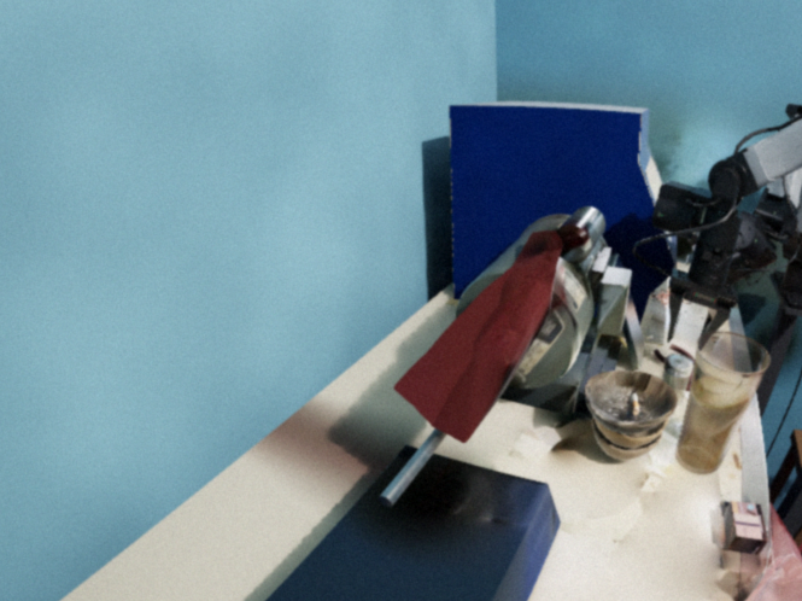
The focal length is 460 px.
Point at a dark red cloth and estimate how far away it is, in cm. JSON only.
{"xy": [431, 384], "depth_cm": 39.4}
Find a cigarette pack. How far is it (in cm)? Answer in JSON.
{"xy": [741, 523], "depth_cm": 34.9}
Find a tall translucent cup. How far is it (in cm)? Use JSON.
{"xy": [733, 368], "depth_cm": 45.8}
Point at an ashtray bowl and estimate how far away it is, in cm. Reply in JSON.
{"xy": [607, 398], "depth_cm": 51.4}
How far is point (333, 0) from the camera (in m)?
0.60
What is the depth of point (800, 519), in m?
0.53
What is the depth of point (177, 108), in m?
0.42
